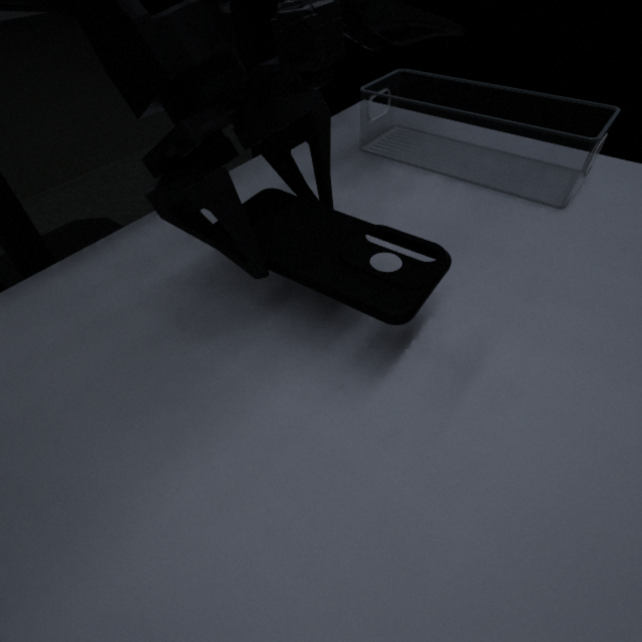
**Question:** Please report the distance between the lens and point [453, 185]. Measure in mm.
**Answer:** 452mm

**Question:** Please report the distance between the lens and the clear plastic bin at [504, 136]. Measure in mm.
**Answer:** 399mm

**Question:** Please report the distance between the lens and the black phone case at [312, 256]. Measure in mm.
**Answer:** 270mm

